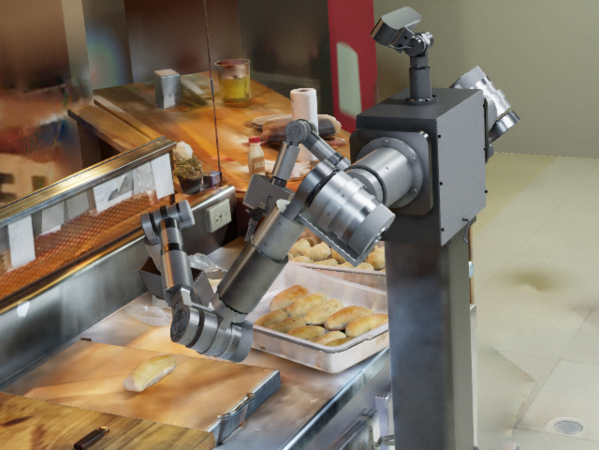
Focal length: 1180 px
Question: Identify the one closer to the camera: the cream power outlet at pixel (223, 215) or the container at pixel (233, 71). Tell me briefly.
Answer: The closer one is the cream power outlet.

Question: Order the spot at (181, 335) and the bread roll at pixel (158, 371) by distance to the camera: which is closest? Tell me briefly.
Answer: That's the spot at (181, 335).

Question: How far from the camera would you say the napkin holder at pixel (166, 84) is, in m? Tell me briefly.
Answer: 4.73 meters or so.

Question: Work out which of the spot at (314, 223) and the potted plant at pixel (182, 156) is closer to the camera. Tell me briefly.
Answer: The spot at (314, 223).

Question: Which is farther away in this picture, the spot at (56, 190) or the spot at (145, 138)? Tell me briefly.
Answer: The spot at (145, 138), it's more distant.

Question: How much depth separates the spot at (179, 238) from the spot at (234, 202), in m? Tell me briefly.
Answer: 1.19 meters, approximately.

